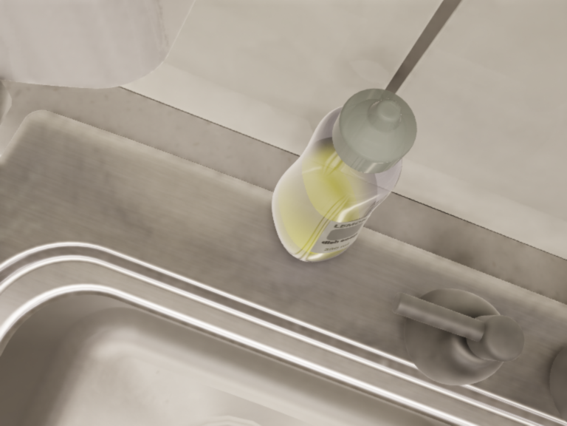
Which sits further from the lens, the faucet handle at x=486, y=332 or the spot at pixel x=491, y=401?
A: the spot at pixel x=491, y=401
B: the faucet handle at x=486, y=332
A
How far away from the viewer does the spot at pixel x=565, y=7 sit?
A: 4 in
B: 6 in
B
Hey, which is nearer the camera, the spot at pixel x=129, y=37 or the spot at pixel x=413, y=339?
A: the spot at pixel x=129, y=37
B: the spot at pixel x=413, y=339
A
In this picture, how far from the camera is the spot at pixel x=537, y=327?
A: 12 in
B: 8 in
A
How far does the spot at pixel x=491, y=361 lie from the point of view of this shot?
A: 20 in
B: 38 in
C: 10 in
C
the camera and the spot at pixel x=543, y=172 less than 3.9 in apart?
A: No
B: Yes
A
